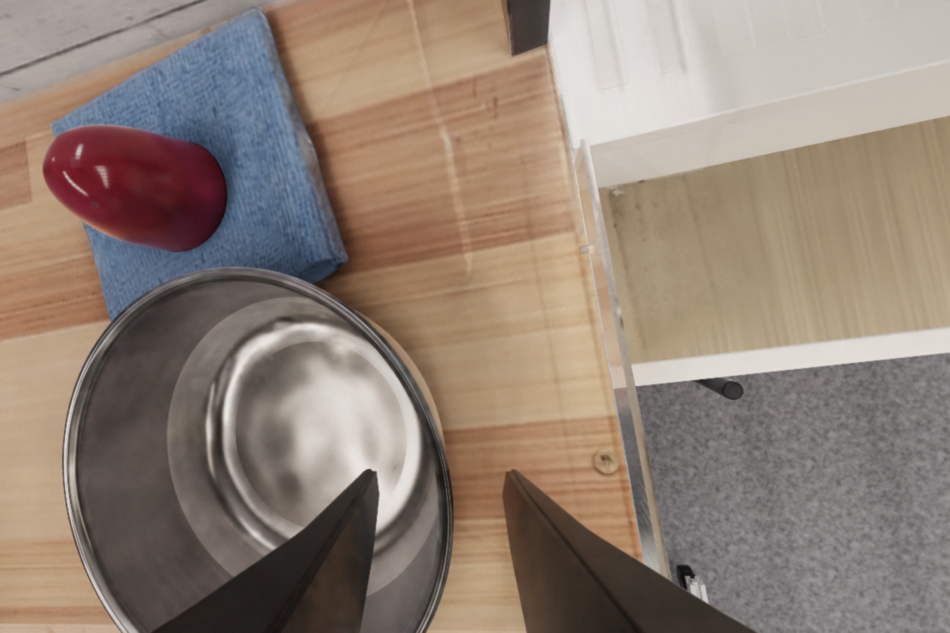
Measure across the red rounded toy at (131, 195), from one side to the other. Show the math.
Physical size: about 3.7 cm
Edge pixels: (120, 240), (148, 130)
Size in the image = sqrt((148 - 120)^2 + (240 - 130)^2) = 114 px
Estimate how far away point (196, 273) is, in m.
0.11
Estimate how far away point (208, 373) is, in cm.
15.7
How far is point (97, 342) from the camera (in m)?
0.12
